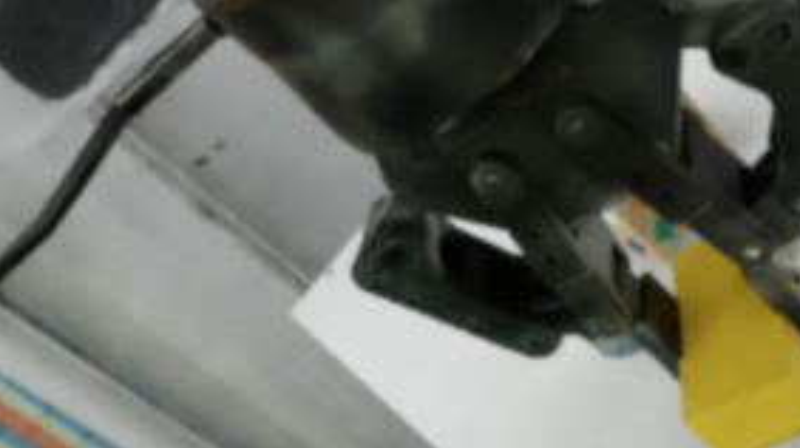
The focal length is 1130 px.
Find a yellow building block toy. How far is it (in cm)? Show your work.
Location: (727, 324)
Opposite edges: (684, 356), (799, 333)
Apparent span = √((799 − 684)² + (356 − 333)²) = 117 px
Real span ≈ 3.2 cm
Distance from the camera = focal length × real span ÷ apparent span = 1130 × 3.2 ÷ 117 = 30.9 cm
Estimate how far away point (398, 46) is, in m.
0.221
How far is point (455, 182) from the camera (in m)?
0.274
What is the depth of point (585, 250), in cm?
28.4
